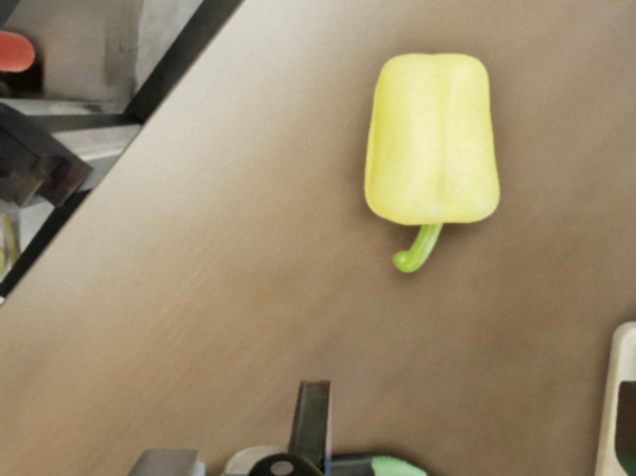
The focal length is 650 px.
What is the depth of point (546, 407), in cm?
27.3
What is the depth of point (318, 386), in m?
0.152
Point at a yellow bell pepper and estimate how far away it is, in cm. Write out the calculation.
Pixel: (414, 165)
Edge pixels: (418, 53), (437, 239)
Span in pixels = sqrt((437 - 418)**2 + (239 - 53)**2) = 187 px
Actual span ~ 6.4 cm
Depth = focal length * actual span / span in pixels = 650 * 6.4 / 187 = 22.2 cm
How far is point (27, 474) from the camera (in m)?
0.277
